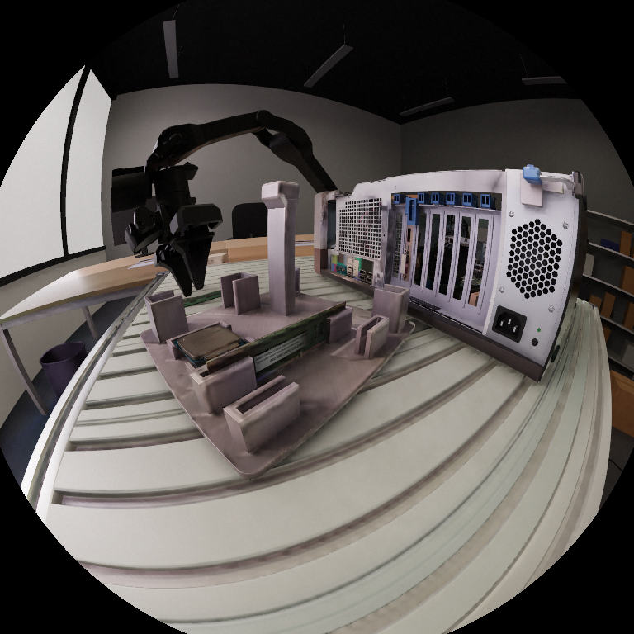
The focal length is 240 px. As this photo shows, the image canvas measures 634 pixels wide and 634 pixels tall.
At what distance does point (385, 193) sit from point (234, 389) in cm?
28.3

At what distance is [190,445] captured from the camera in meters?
0.10

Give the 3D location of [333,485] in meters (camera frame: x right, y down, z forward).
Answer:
(0.008, 0.076, 0.087)

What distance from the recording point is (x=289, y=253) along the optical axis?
233 millimetres

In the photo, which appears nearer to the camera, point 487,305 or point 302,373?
point 302,373

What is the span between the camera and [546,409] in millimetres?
108

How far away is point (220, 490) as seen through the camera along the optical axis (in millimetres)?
86

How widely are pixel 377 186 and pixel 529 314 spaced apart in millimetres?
242

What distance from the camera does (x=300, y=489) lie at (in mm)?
85

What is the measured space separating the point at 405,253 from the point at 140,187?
38.1 centimetres

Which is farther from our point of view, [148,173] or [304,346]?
[148,173]

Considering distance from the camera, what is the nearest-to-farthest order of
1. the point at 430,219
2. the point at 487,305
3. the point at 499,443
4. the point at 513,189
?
the point at 499,443
the point at 513,189
the point at 487,305
the point at 430,219

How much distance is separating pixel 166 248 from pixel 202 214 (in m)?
0.12

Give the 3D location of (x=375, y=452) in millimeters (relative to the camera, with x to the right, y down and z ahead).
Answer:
(30, 69, 104)

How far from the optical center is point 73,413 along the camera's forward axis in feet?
0.31

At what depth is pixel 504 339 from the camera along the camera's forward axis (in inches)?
6.42

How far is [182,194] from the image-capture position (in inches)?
10.93
